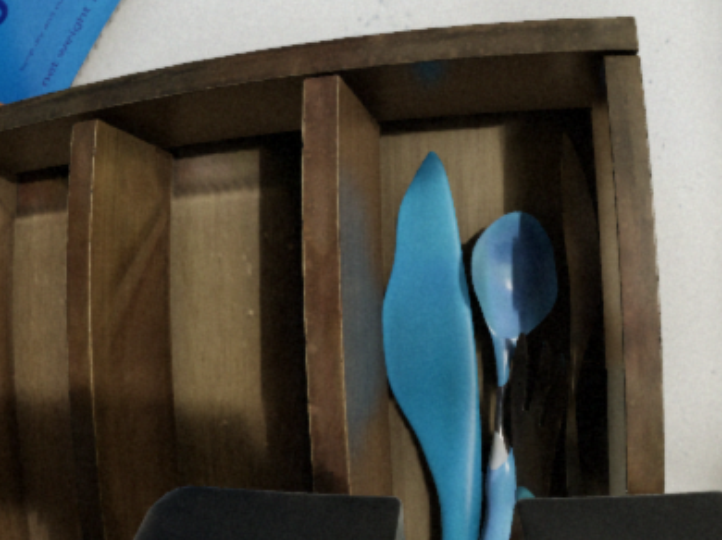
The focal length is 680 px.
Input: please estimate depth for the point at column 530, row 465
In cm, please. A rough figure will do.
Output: 17 centimeters.
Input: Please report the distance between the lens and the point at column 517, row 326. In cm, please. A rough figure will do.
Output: 18 centimeters.
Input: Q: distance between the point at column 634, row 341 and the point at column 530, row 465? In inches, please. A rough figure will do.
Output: 2 inches.
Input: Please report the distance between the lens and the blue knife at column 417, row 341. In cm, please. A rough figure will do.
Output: 19 centimeters.
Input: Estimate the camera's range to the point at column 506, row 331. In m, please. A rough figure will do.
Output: 0.18 meters.
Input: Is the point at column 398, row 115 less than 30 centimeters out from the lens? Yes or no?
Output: Yes.
